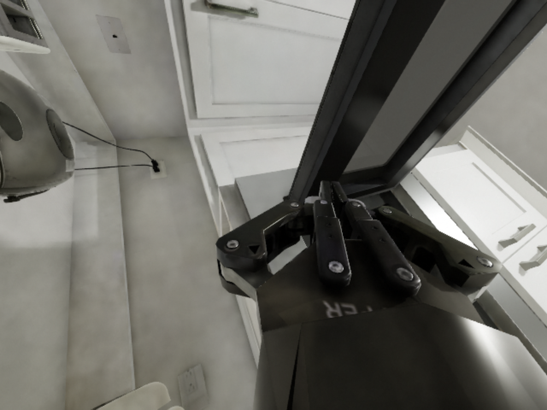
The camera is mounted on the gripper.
How much deeper does the point at <73, 102> sit in the image than the point at <238, 73> in m? A rough figure will do. -> Around 0.19 meters
Does the point at <245, 179> or the point at <399, 57> sit farther from the camera? -> The point at <245, 179>
What distance is the point at <73, 342> from the camera at in m? A rough figure will do. -> Around 0.68 meters
